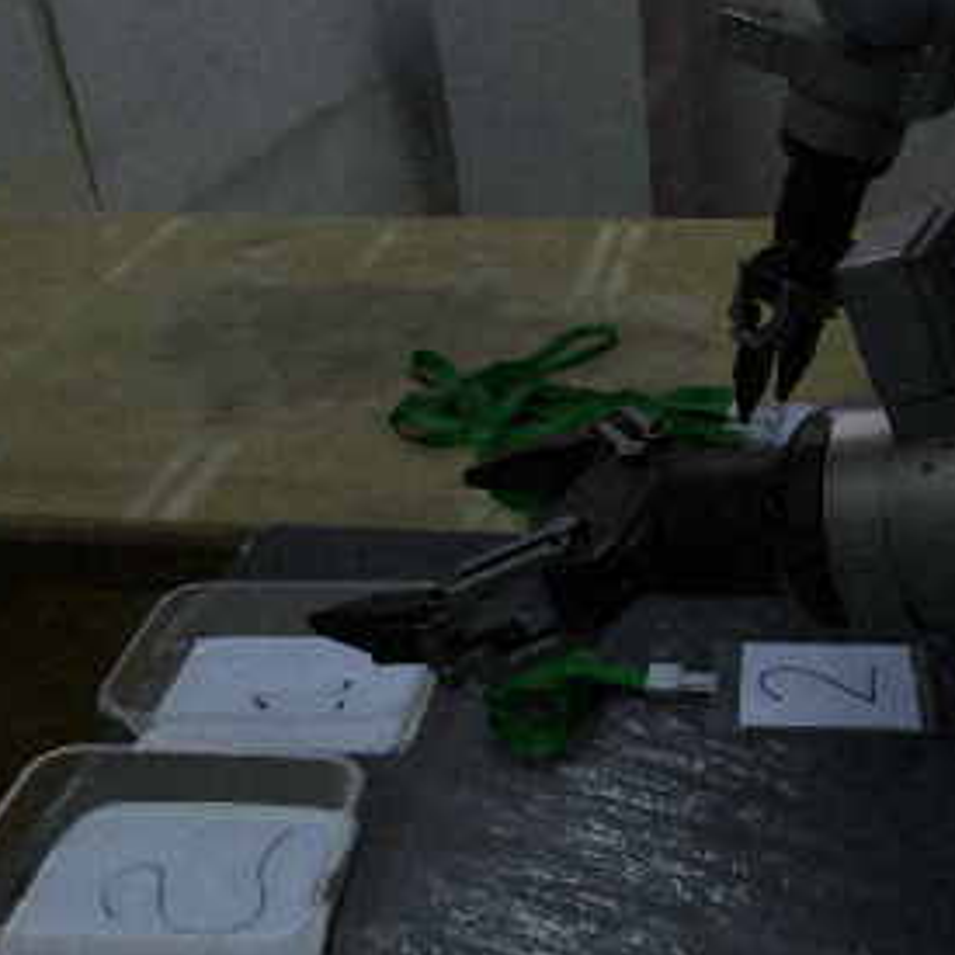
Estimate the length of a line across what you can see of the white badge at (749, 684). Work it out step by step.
True span ≈ 15.3 cm
Edges: (646, 683), (930, 688)
Span in the image = √((930 − 646)² + (688 − 683)²) = 284 px
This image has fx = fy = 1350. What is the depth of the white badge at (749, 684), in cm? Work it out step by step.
Depth = focal length × true span / span in the image = 1350 × 15.3 / 284 = 72.7 cm
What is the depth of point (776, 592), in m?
0.419
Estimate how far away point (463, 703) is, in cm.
73.5
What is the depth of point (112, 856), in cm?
64.6
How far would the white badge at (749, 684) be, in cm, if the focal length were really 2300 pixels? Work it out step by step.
Depth = focal length × true span / span in the image = 2300 × 15.3 / 284 = 123.9 cm
